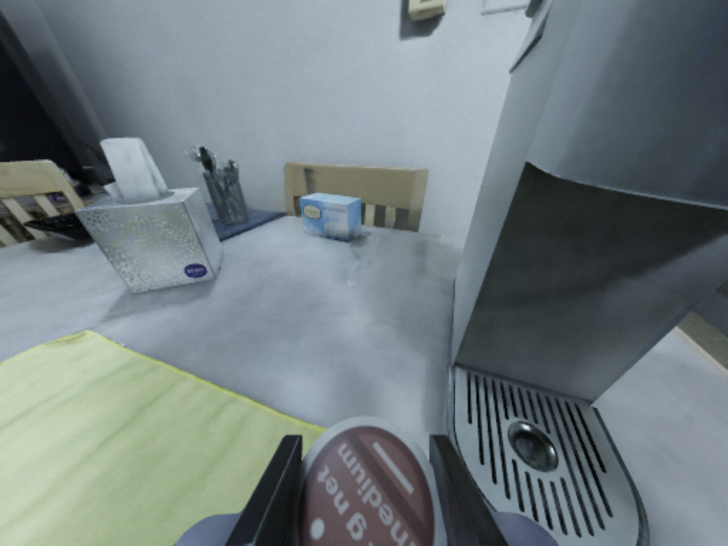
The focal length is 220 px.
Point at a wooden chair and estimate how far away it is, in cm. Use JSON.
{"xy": [374, 182], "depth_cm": 58.8}
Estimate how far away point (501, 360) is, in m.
0.177
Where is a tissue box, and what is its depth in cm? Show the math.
Position in the image: (144, 245)
Edge pixels: (143, 202), (159, 288)
Size in the image = √((159 - 143)² + (288 - 202)²) = 87 px
Physical size ≈ 13.3 cm
Distance from the camera = focal length · physical size / size in the image = 220 · 13.3 / 87 = 33.6 cm
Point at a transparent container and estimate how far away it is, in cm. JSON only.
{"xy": [228, 202], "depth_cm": 54.9}
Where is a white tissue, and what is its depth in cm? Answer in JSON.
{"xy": [142, 181], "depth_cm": 31.1}
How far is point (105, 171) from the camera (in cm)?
109.2
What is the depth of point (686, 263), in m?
0.108
